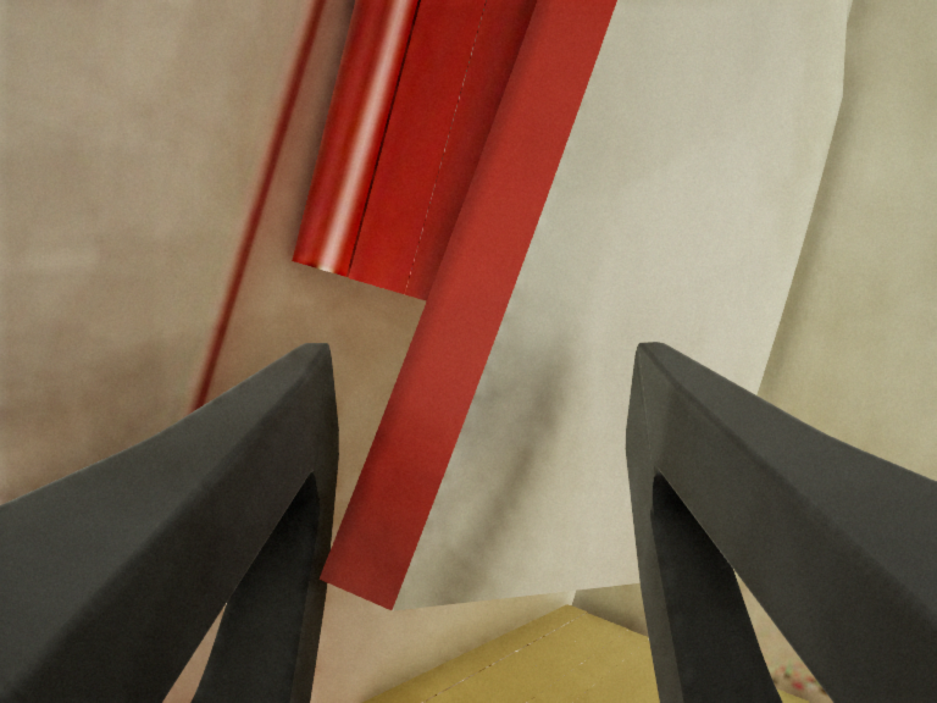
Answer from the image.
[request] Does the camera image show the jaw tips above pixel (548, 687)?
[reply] yes
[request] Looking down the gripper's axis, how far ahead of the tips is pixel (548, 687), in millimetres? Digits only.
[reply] 58
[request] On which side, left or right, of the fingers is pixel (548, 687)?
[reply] right
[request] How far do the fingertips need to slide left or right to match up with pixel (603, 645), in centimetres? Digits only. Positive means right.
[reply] 3.9
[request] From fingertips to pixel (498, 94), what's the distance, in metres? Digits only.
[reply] 0.038
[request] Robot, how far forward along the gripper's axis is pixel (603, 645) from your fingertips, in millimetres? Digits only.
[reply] 98
